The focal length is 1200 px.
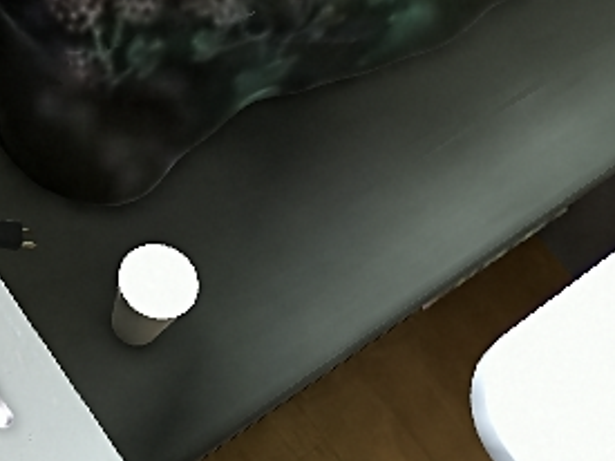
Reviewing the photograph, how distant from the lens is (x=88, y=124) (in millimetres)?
1357

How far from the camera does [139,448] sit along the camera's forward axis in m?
1.34

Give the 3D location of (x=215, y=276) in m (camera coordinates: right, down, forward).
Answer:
(-0.113, 0.056, 1.473)

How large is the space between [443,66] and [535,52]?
16.5cm

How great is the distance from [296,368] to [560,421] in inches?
12.79

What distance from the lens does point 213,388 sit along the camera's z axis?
4.623ft

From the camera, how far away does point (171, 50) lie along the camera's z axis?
137.3 centimetres

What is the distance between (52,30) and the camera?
1.29 m

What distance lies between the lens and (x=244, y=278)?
4.877ft

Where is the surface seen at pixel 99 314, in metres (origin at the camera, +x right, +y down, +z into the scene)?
(-0.244, 0.099, 1.395)

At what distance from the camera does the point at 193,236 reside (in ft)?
4.88

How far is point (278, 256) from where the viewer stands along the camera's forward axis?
151.8cm
